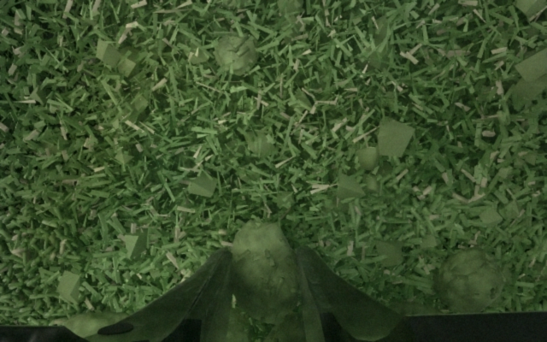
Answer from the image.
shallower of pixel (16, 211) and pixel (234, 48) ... pixel (234, 48)
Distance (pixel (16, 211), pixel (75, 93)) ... 5.9 centimeters
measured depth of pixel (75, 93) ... 14.7 centimeters
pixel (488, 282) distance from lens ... 14.1 centimeters
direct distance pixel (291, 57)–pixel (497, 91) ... 7.9 centimeters
